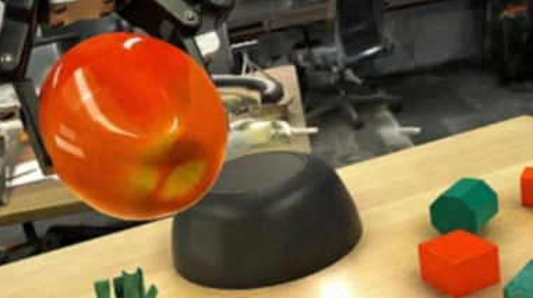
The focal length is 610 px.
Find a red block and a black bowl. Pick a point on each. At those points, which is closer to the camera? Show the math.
Red block: pixel (444, 266), depth ≈ 39.6 cm
Black bowl: pixel (309, 222), depth ≈ 46.7 cm
Comparison: 39.6 < 46.7
Closer to the camera: red block
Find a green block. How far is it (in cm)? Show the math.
Location: (482, 202)
Edge pixels: (438, 232), (489, 185)
Size in the image = √((489 − 438)² + (232 − 185)²) = 69 px
Physical size ≈ 5.2 cm
Depth = focal length × physical size ÷ size in the image = 610 × 5.2 ÷ 69 = 46.0 cm
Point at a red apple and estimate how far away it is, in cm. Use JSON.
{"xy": [116, 151], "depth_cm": 22.2}
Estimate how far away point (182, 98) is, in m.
0.230
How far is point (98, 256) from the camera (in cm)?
59.0
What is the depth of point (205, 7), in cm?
28.5
